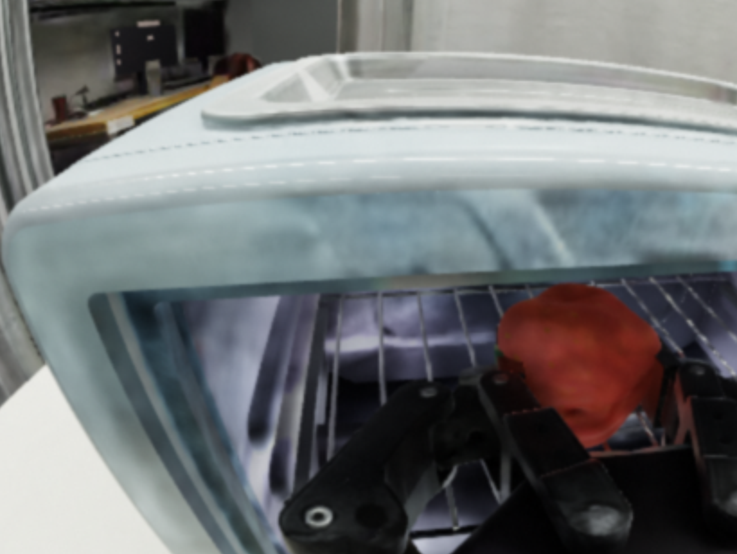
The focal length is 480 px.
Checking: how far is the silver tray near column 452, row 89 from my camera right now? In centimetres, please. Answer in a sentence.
From the viewpoint of this photo, the silver tray near column 452, row 89 is 16.3 cm away.
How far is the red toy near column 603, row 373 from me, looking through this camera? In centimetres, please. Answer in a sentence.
The range from the camera to the red toy near column 603, row 373 is 11.7 cm.
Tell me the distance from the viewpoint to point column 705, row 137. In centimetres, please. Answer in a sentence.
In camera coordinates, point column 705, row 137 has a depth of 6.7 cm.
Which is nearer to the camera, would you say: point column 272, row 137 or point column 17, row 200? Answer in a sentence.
Comparing point column 272, row 137 and point column 17, row 200, the smaller distance from the camera belongs to point column 272, row 137.
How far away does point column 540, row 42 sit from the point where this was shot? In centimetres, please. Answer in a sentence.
The camera is separated from point column 540, row 42 by 87.2 cm.
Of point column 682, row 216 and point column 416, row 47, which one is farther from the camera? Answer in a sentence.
Between point column 416, row 47 and point column 682, row 216, the object deeper in the scene is point column 416, row 47.
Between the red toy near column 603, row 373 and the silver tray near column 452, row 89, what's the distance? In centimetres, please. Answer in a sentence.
The silver tray near column 452, row 89 lies at a distance from the red toy near column 603, row 373 of about 11.1 cm.
